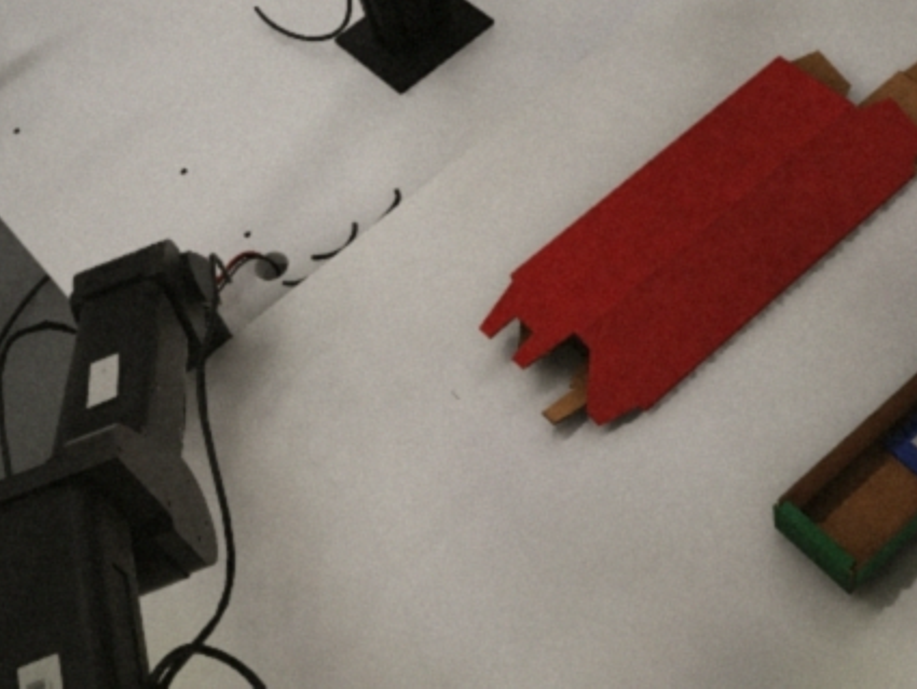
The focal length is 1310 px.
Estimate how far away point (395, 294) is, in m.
0.901
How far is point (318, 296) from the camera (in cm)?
91.1
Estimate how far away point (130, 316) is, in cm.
75.0
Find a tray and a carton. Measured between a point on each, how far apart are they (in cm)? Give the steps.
Tray: at (879, 504), depth ≈ 75.9 cm
Carton: at (818, 178), depth ≈ 86.6 cm
Offset in the image plane ≈ 20.3 cm
Depth offset = 86.6 − 75.9 = 10.7 cm
Total distance = √(offset in the image plane² + depth offset²) = √(20.3² + 10.7²) = 22.9 cm
